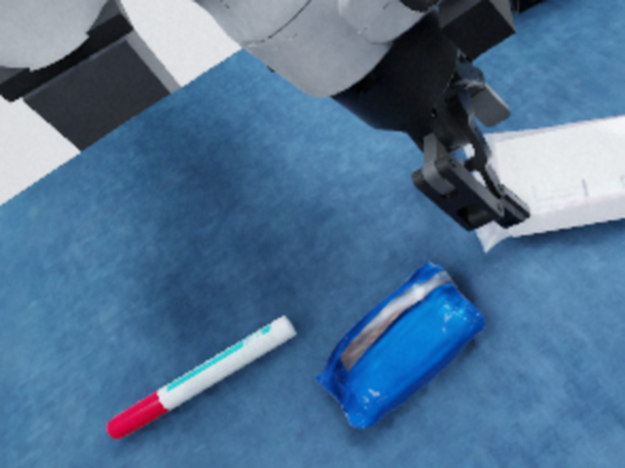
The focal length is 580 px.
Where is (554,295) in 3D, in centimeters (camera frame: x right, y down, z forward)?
(16.6, 4.2, 37.6)

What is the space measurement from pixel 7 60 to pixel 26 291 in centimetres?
31.9

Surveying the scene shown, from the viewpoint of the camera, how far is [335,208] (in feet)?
1.607

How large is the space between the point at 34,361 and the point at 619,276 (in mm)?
470

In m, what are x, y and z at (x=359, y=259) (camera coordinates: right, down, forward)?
(0.039, 0.020, 0.455)

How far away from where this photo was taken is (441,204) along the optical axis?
0.328 m

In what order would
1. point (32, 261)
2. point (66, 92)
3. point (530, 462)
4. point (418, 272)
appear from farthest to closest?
point (66, 92) → point (32, 261) → point (418, 272) → point (530, 462)

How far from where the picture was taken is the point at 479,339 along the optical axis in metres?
0.382

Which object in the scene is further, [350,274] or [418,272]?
[350,274]

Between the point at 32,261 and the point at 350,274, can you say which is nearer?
the point at 350,274

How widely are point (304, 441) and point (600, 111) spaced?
0.337m

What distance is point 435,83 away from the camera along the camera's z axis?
0.305 metres

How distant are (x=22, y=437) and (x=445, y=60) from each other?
428 millimetres

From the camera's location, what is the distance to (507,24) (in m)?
0.252

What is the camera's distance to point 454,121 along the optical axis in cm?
33.6

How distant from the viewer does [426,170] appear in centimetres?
31.4

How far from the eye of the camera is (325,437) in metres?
0.393
